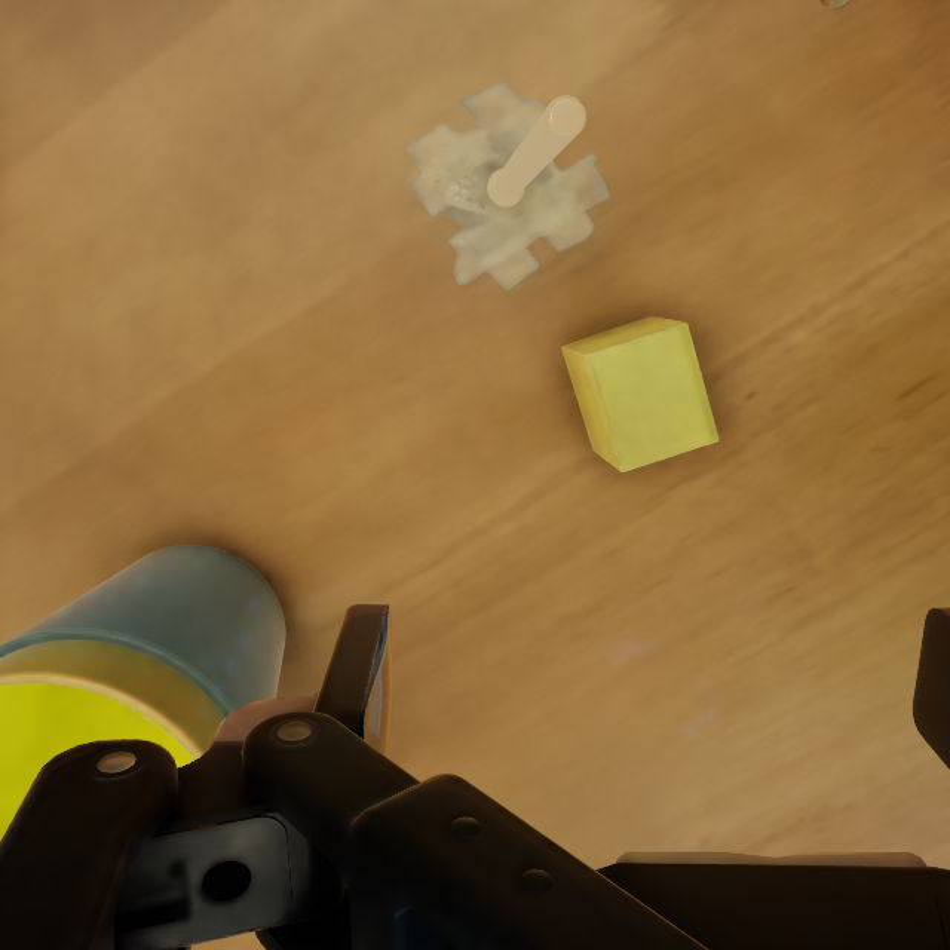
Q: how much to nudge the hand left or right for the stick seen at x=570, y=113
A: left by 0.012 meters
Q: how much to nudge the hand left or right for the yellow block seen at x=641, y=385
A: right by 0.015 meters
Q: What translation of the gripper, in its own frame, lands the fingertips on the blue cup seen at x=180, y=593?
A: left by 0.106 meters, then down by 0.028 meters, then forward by 0.079 meters
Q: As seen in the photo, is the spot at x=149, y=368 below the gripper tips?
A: no
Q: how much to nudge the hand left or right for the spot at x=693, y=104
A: right by 0.030 meters
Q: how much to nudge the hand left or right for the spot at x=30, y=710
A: left by 0.148 meters
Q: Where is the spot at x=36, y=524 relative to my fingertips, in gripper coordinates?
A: left by 0.165 meters, then down by 0.026 meters, then forward by 0.129 meters
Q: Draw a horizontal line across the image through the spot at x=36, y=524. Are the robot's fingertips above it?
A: no
